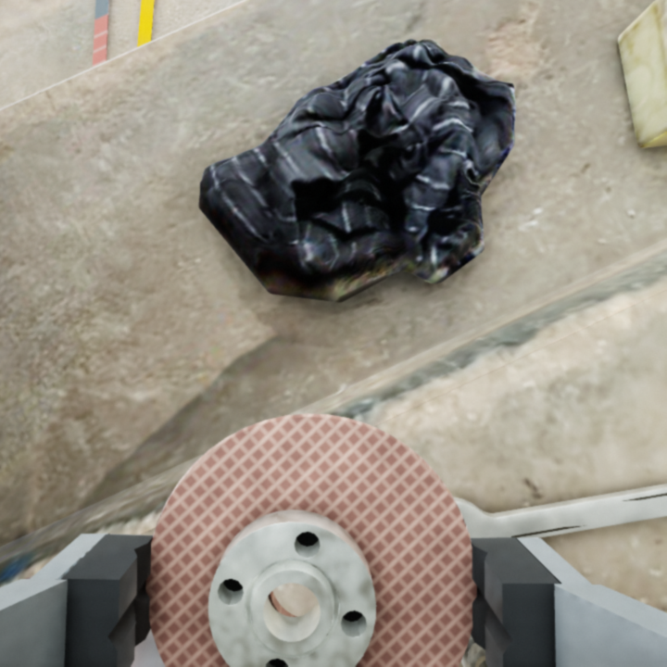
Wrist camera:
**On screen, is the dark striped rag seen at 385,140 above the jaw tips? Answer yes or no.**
Yes.

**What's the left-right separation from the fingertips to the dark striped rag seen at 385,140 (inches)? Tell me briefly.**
1.5 inches to the right or so.

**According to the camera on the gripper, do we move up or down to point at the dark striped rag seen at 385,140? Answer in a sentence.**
That's a move up.

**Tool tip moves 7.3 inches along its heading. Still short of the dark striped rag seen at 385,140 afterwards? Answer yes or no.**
No.

